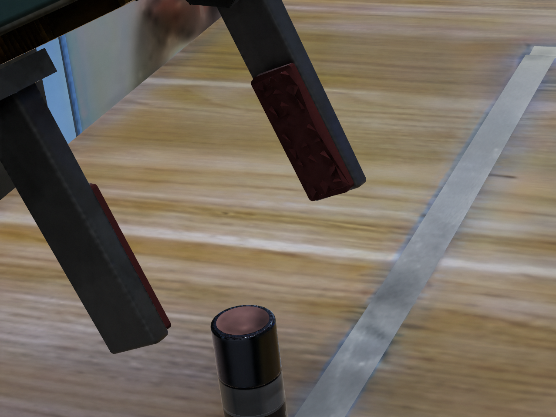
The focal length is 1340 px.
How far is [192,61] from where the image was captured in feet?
2.629

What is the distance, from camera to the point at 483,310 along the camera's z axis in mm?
516

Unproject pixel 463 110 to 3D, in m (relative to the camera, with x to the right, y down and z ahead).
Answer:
(0.096, -0.051, 0.692)

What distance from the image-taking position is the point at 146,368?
0.505 metres

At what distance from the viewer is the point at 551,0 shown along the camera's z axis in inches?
32.69

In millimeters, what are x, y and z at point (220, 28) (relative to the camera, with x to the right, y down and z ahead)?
(-37, -115, 850)

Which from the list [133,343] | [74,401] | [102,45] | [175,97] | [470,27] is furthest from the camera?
[102,45]

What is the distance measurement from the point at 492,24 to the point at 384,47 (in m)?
0.070

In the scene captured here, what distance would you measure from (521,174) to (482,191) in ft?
0.079

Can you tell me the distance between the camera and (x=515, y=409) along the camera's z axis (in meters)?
0.457

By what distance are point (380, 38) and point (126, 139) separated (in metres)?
0.183

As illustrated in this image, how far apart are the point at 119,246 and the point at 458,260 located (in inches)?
10.29

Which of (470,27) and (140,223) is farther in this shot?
(470,27)

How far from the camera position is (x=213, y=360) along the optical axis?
1.658 ft

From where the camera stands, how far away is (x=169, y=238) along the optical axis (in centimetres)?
59.8

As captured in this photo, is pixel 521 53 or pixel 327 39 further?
pixel 327 39

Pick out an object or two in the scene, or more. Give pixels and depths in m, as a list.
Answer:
- black cylinder (237,365): 0.375 m

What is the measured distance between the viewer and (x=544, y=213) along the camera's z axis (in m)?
0.582
